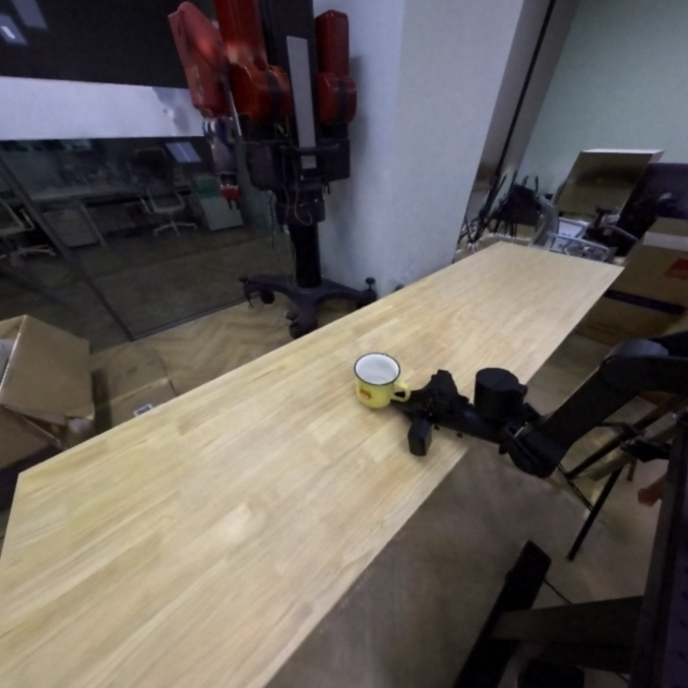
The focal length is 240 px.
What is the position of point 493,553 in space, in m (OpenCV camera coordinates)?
(0.536, 0.766, 0.857)

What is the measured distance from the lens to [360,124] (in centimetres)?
150.9

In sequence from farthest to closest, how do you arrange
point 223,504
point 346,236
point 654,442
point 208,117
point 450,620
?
1. point 346,236
2. point 208,117
3. point 450,620
4. point 654,442
5. point 223,504

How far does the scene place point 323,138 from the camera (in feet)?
4.516

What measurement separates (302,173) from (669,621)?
178.7 cm

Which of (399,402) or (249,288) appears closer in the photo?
(399,402)

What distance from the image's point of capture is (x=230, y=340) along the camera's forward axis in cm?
184.7

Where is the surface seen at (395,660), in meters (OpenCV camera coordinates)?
(0.147, 0.927, 0.675)

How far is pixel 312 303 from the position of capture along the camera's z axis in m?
1.792

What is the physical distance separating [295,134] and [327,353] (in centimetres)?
127.7

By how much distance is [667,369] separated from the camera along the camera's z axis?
20.9 centimetres

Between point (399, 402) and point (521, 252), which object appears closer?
point (399, 402)

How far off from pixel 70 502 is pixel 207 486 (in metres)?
0.231

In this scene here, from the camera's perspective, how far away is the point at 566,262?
1115 millimetres

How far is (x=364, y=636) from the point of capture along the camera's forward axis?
2.326ft

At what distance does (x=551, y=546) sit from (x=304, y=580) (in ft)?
3.499

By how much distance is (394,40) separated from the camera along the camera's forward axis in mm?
1186

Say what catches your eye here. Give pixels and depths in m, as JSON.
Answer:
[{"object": "yellow mug", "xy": [380, 390], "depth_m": 0.485}, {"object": "grey chair", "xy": [551, 230], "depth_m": 1.633}]
